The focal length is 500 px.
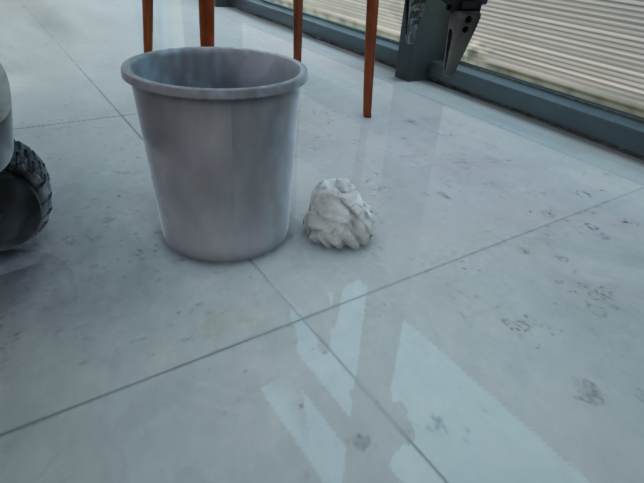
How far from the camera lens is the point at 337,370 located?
1.736 feet

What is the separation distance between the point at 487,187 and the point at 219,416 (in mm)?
673

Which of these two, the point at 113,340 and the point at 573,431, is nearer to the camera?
the point at 573,431

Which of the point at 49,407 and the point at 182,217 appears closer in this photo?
the point at 49,407

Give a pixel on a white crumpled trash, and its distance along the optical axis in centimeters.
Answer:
(346, 217), 69.3 centimeters

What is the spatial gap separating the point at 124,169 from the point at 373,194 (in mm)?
455

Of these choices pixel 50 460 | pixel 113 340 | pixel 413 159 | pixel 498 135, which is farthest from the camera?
pixel 498 135

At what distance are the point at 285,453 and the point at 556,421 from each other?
268 mm

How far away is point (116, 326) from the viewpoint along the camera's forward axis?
0.565 m

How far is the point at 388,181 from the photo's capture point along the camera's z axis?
0.931 m

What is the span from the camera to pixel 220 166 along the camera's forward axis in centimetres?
59.5

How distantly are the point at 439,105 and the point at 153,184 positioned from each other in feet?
3.059

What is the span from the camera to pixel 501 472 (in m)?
0.440

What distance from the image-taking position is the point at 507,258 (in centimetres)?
73.2

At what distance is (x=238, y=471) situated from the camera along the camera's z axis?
426 mm

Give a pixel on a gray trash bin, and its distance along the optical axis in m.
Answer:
(242,102), 0.558 m

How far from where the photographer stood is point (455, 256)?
72.8 cm

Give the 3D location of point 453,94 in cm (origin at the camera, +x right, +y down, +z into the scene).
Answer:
(38.9, -43.6, 147.3)

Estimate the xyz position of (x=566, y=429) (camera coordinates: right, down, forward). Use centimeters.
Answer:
(23.7, 18.2, 48.3)
